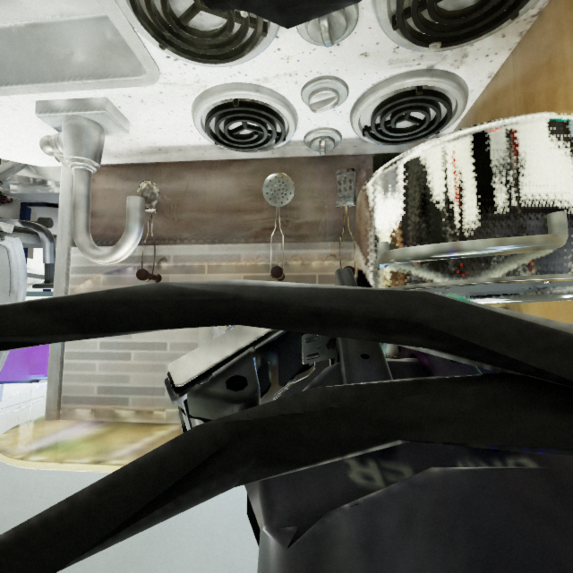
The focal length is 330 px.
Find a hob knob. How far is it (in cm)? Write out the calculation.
Location: (327, 98)
Edges: (308, 104), (339, 94)
Size in the image = sqrt((339 - 308)**2 + (104 - 94)**2) = 33 px
True size ~ 3.5 cm
Depth = focal length * true size / size in the image = 330 * 3.5 / 33 = 35.0 cm
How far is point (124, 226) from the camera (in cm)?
53.7
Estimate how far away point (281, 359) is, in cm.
11.3
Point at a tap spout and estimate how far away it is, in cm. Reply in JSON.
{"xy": [126, 246], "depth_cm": 37.2}
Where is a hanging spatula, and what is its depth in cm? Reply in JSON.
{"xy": [341, 188], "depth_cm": 44.9}
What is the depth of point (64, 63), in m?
0.356
